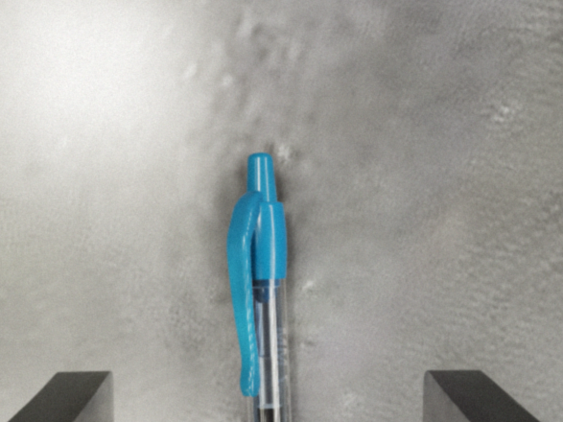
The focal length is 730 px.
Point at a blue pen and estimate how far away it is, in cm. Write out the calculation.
Location: (253, 285)
Edges: (239, 385), (289, 383)
Span in the image = √((289 − 239)² + (385 − 383)²) = 50 px
Physical span ≈ 1.2 cm
Depth = focal length × physical span ÷ span in the image = 730 × 1.2 ÷ 50 = 17.5 cm
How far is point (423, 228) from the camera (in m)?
0.172
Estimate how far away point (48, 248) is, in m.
0.174
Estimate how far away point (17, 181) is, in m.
0.175
